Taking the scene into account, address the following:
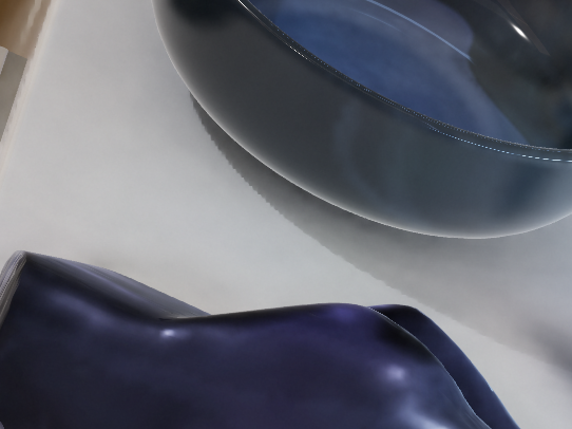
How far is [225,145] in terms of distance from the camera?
1.012 m

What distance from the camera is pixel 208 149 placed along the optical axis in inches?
39.63

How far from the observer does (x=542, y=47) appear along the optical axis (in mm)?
1086

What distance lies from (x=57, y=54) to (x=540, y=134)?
16.9 cm

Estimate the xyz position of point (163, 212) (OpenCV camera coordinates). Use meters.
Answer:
(-0.038, 0.000, 0.969)

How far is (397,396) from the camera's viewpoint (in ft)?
2.811

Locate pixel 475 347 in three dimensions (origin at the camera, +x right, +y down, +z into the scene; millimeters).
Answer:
(60, 42, 985)

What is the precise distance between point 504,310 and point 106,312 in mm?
208

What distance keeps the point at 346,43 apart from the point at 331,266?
0.112 m

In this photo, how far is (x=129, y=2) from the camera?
105.4cm

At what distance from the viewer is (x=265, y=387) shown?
2.764 ft

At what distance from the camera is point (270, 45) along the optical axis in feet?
3.098

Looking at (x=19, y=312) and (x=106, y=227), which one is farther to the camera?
(x=106, y=227)

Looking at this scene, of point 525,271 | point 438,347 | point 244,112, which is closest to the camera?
point 438,347

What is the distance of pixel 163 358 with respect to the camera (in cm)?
83.4

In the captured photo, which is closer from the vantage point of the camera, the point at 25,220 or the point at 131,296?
the point at 131,296

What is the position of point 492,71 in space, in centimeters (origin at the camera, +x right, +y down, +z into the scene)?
(7.1, -4.9, 108.2)

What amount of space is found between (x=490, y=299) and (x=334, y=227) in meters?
0.056

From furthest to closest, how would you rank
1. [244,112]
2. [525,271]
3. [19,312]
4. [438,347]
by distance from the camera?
[525,271] > [244,112] > [438,347] > [19,312]

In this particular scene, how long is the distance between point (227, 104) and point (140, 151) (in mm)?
36

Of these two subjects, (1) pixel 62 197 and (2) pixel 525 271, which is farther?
(2) pixel 525 271

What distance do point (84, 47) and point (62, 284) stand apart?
0.199 metres

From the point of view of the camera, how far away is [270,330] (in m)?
0.854
